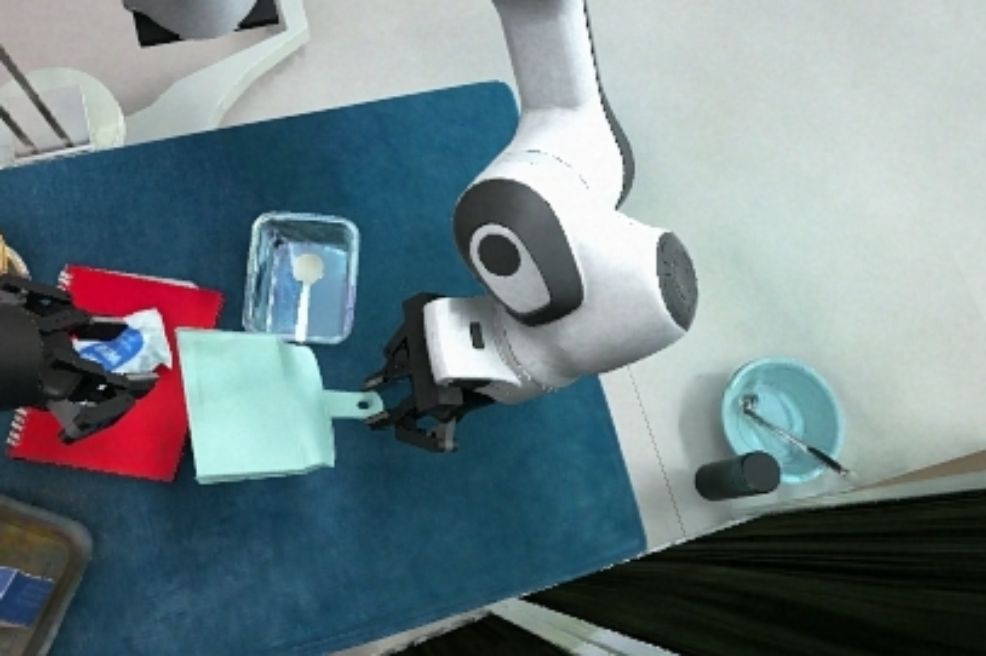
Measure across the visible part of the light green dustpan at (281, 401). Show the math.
Actual span ~ 12.1 cm
Opposite edges: (275, 334), (289, 474)
Span in the image = sqrt((289 - 275)**2 + (474 - 334)**2) = 141 px
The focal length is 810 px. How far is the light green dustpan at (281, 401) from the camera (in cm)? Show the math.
Distance from the camera = focal length * actual span / span in the image = 810 * 12.1 / 141 = 69.5 cm
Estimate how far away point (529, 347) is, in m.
0.602
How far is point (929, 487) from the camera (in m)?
1.061
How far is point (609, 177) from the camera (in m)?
0.600
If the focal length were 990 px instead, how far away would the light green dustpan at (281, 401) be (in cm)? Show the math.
Distance from the camera = focal length * actual span / span in the image = 990 * 12.1 / 141 = 85.0 cm
